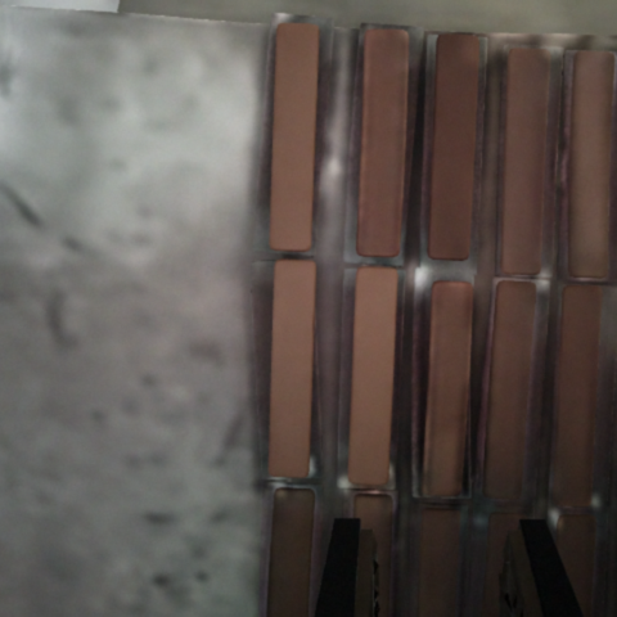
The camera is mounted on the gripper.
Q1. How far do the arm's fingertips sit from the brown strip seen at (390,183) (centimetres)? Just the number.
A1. 11.6

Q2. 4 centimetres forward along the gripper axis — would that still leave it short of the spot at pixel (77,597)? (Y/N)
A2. Y

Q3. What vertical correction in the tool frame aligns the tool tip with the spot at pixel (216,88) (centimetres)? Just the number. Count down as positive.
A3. -6.8

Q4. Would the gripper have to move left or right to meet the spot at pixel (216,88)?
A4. left

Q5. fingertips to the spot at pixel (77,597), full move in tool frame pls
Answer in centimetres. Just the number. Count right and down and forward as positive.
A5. (-10.5, 7.7, 6.9)

